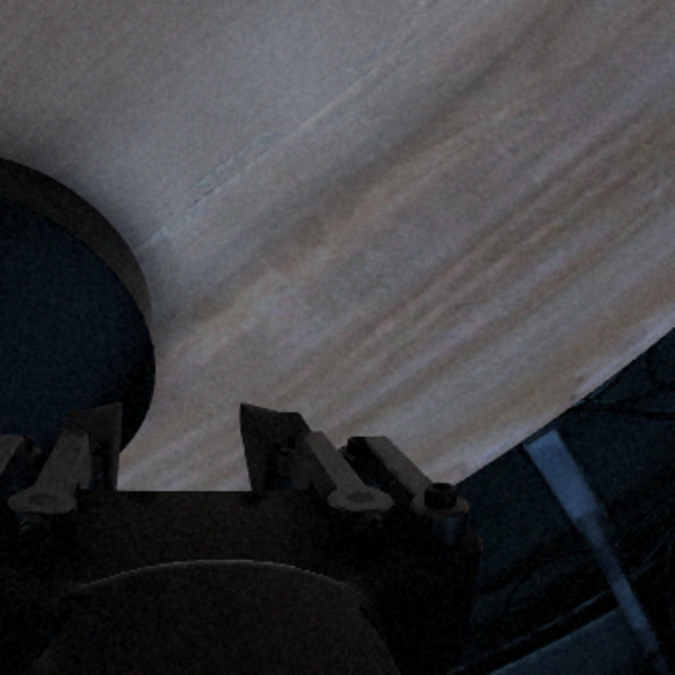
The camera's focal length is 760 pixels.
Quick one: the spot at (21,285) or the spot at (61,219), which is farther out from the camera? The spot at (21,285), it's more distant.
Work out whether the spot at (576,603) or the spot at (166,591) is the more distant one. The spot at (576,603) sits farther back.
i need the depth for the spot at (45,637) 0.090m or so.
